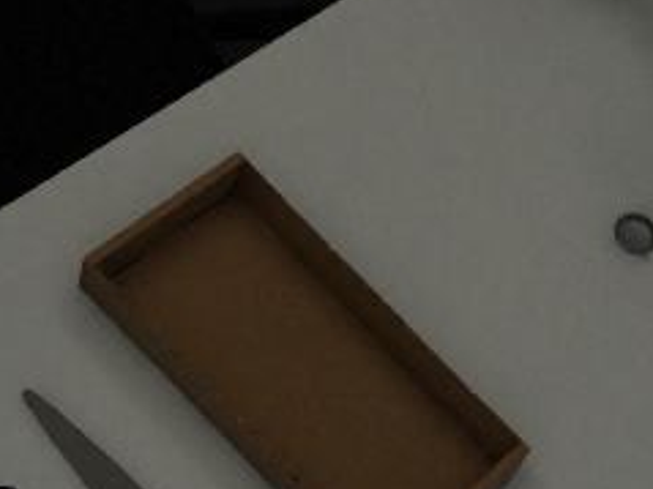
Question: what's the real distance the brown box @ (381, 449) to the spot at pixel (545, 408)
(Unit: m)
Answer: 0.11 metres

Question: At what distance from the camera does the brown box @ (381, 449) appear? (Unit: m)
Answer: 1.30 metres

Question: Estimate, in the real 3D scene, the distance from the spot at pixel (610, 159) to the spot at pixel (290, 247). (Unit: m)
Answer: 0.23 metres

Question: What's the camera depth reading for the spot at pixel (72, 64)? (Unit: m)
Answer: 1.69 metres

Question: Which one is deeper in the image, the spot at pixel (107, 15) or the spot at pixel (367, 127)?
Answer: the spot at pixel (107, 15)

